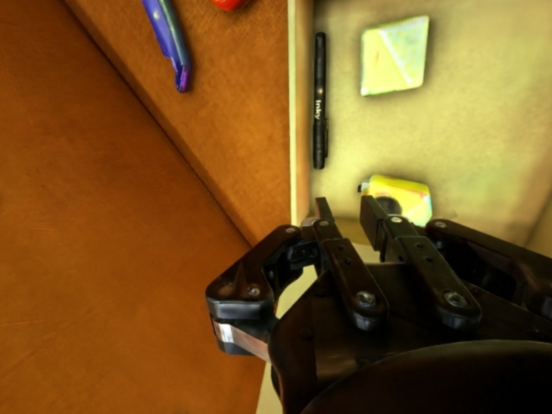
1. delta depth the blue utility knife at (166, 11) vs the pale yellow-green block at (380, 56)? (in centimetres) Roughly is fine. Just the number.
7
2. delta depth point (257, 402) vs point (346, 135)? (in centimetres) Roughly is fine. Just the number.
7
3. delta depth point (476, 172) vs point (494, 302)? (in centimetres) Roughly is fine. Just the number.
16
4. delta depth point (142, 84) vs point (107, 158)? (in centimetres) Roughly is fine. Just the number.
5
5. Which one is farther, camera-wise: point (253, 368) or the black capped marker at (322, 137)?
point (253, 368)
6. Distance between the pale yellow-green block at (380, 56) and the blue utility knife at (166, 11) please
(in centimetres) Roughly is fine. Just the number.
25
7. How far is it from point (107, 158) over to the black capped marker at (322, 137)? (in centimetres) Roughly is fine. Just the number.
29
